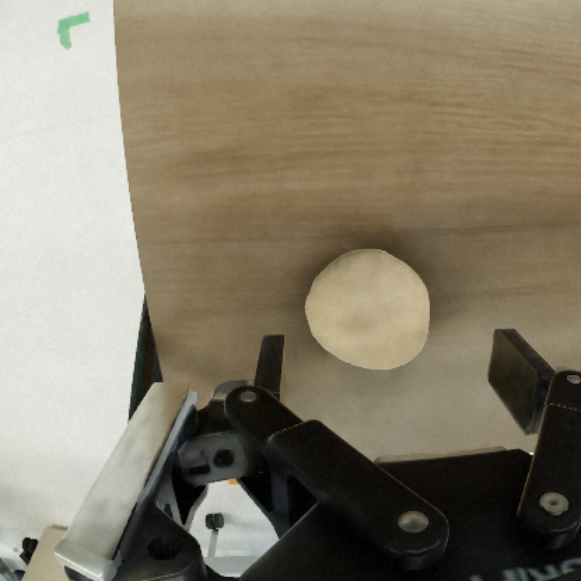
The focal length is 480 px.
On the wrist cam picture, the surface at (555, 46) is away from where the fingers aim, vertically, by 0.12 metres up.
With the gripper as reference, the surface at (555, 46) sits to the right.
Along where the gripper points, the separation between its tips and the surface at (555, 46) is 0.04 metres.
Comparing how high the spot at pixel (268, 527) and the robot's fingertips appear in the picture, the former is lower.
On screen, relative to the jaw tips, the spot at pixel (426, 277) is higher.
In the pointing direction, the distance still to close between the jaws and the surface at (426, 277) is 0.05 metres.
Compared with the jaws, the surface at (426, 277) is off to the right.
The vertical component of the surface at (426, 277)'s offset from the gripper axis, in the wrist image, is 0.01 metres up.
